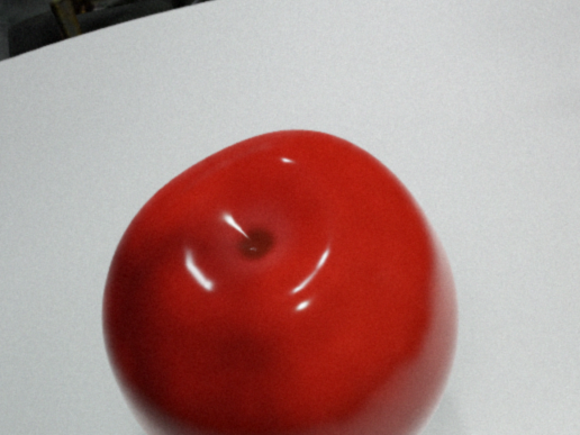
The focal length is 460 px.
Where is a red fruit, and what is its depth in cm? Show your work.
Pixel: (327, 271)
Endpoints: (124, 400), (441, 241)
Span in the image = sqrt((441 - 124)**2 + (400 - 241)**2) = 355 px
True span ~ 6.0 cm
Distance = focal length * true span / span in the image = 460 * 6.0 / 355 = 7.8 cm
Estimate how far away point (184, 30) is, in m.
0.285
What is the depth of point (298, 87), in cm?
22.8
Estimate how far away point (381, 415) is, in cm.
7.2
